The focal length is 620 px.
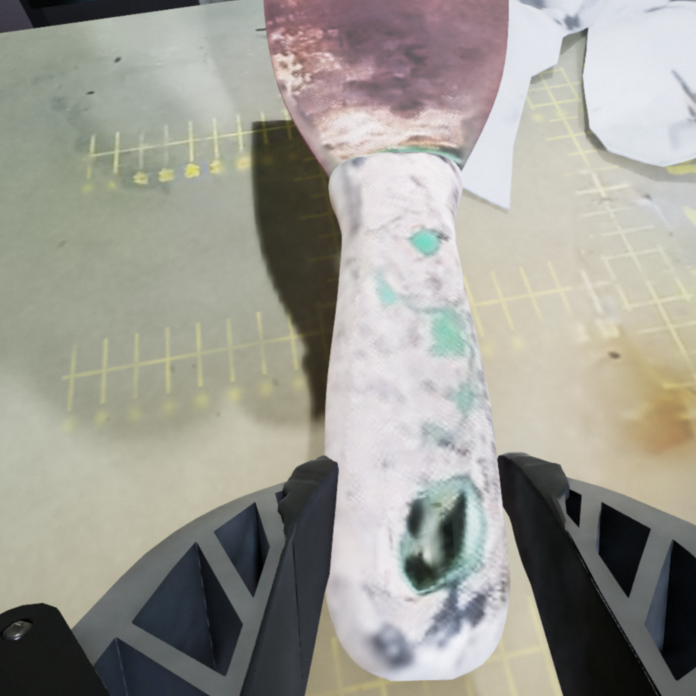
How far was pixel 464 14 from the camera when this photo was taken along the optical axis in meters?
0.18

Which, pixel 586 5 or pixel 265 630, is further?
pixel 586 5

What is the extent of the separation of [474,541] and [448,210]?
0.07 m

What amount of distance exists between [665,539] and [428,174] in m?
0.09

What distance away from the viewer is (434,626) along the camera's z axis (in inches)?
3.85

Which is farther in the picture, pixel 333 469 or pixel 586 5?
pixel 586 5

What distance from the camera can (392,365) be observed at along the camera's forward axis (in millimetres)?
117

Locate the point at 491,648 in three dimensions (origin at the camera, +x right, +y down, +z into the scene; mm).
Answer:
(23, 48, 100)

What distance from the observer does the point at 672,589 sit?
0.08 m

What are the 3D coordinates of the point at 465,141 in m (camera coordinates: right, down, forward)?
(0.030, -0.053, 0.157)

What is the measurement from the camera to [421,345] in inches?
4.69

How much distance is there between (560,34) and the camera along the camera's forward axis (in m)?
0.26

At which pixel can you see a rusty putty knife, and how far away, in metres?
(416, 535), 0.112 metres

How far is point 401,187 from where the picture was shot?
13.9cm

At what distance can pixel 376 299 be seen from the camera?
4.93 inches

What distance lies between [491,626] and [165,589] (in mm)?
53

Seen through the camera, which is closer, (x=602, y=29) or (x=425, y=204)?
(x=425, y=204)

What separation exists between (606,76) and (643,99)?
2.2 cm
